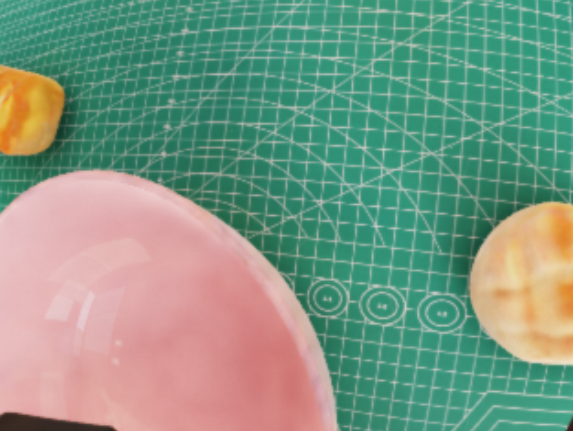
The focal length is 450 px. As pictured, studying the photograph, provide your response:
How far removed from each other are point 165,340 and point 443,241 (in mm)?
166

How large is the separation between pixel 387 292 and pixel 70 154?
22.9 cm

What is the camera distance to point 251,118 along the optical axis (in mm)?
248

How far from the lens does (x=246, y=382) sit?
231 mm

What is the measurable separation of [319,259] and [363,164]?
5.5 cm

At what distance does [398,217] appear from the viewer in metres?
0.22

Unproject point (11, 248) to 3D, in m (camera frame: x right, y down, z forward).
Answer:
(-0.136, 0.014, 0.193)

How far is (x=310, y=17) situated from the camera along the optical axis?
0.791ft

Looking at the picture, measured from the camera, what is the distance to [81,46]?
29.2cm

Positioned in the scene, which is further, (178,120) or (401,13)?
(178,120)

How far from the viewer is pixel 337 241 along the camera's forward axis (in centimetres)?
23.0

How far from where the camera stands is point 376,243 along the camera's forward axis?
0.734 feet

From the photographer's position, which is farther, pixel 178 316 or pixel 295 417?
pixel 178 316

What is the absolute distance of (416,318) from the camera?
0.22 meters

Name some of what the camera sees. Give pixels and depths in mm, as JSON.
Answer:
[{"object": "light brown bread", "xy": [548, 272], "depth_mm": 157}]

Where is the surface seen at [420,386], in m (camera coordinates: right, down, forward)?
(0.069, 0.088, 0.213)

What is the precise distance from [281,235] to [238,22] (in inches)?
5.17

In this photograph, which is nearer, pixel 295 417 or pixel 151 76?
pixel 295 417
